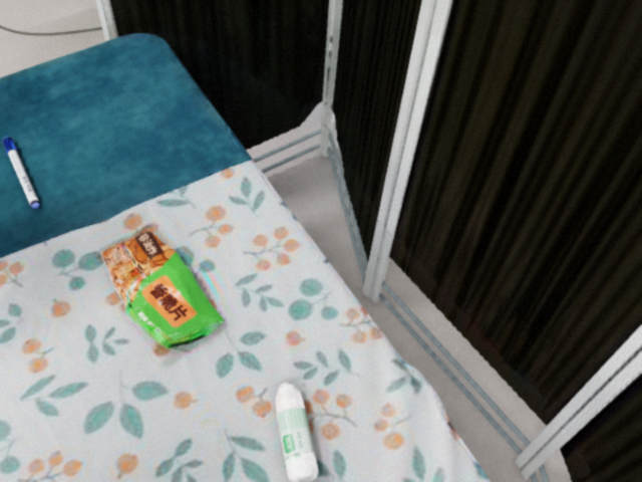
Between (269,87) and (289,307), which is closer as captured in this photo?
(289,307)

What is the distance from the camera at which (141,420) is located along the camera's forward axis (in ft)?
2.900

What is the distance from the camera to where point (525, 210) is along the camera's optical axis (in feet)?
3.632

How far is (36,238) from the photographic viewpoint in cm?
102.9

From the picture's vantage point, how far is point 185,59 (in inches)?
58.45

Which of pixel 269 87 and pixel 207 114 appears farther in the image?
pixel 269 87

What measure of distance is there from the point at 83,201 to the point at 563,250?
73.8 centimetres

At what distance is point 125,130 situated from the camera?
3.783ft

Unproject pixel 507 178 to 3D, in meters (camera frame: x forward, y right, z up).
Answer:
(1.105, 0.293, 0.099)

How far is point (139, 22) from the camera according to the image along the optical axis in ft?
4.433

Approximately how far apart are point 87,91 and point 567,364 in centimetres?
95.0

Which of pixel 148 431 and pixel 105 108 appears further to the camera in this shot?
pixel 105 108

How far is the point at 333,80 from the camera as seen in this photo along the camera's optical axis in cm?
177.8

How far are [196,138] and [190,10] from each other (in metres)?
0.385

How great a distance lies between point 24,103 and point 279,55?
0.644 meters

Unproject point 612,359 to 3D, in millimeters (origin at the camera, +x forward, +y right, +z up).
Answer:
(1099, 457, -186)

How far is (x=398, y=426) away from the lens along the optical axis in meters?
0.894
